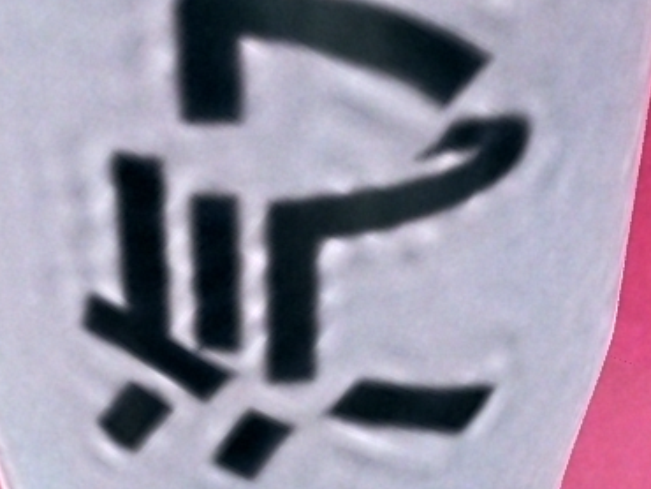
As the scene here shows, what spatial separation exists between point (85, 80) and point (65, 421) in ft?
0.091

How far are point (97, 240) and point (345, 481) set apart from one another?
2.5 cm

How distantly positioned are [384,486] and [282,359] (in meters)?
0.014

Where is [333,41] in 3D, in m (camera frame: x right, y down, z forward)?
(0.000, -0.012, 0.067)

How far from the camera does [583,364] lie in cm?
9.3

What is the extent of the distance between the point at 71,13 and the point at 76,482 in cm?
3.8

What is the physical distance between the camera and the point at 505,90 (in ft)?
0.239

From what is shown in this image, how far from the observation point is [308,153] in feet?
0.232

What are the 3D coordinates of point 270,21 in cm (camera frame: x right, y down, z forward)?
(-0.3, -1.3, 6.6)

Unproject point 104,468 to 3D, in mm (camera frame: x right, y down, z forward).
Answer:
(-16, 17, 86)

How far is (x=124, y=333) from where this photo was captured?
7.9 cm

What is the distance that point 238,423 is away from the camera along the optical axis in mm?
81

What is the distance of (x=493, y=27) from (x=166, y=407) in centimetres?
3.4

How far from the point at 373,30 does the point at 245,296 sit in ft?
0.065

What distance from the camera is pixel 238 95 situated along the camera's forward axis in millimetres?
69

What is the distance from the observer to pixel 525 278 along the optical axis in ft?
0.268

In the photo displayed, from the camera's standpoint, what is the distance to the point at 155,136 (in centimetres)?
7.1

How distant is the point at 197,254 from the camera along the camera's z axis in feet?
0.244
